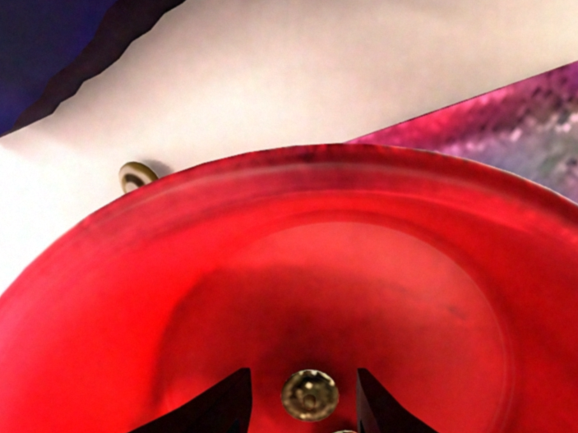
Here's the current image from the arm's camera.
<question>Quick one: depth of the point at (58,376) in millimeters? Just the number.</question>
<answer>84</answer>
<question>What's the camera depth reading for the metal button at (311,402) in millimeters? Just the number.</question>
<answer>108</answer>
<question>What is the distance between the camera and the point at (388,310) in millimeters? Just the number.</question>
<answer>106</answer>
